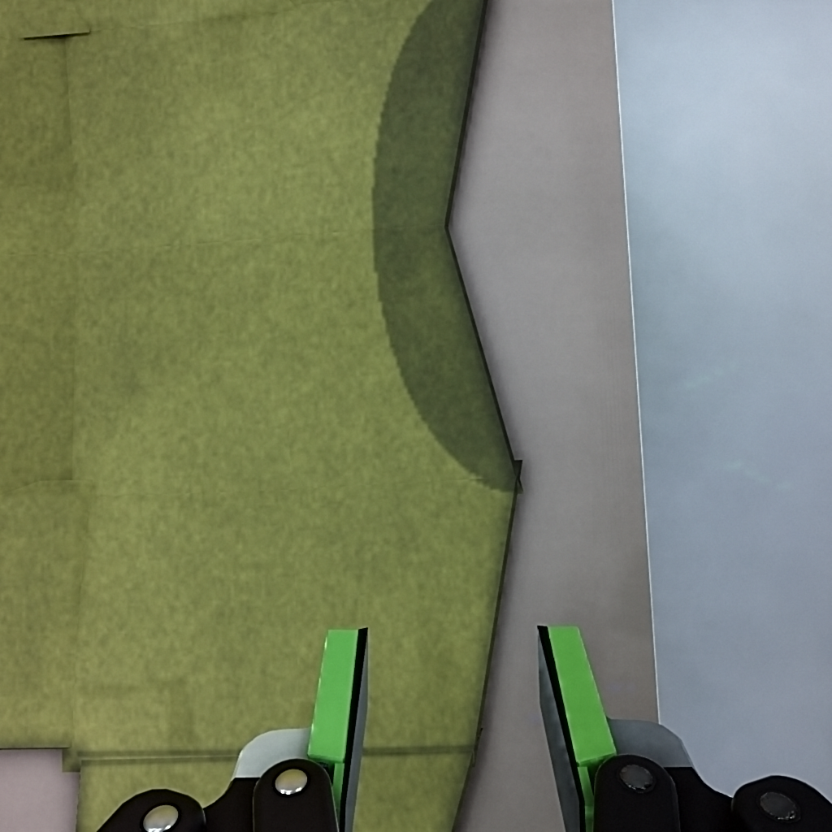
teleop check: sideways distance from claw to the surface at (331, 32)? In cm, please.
3.8 left

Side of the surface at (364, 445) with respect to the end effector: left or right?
left

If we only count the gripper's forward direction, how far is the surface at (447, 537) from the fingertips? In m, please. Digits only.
0.071

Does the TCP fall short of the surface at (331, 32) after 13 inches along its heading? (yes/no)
No.

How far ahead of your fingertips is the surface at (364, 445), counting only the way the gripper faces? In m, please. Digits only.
0.084

